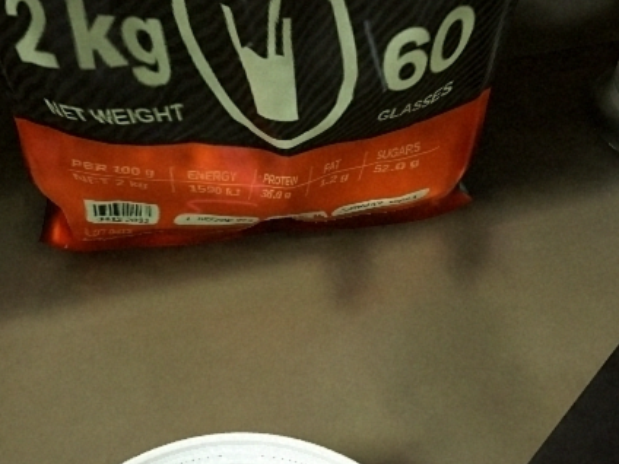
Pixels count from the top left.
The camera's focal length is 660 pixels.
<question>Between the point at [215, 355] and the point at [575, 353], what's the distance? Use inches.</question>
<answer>approx. 7.9 in</answer>
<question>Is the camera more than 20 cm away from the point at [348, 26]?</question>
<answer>yes</answer>
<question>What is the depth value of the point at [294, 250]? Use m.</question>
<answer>approx. 0.425 m</answer>
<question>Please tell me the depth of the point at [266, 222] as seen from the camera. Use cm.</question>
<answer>approx. 43.2 cm</answer>
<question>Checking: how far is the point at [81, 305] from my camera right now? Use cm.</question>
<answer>approx. 38.6 cm</answer>
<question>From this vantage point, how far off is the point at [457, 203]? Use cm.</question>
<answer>approx. 45.6 cm</answer>
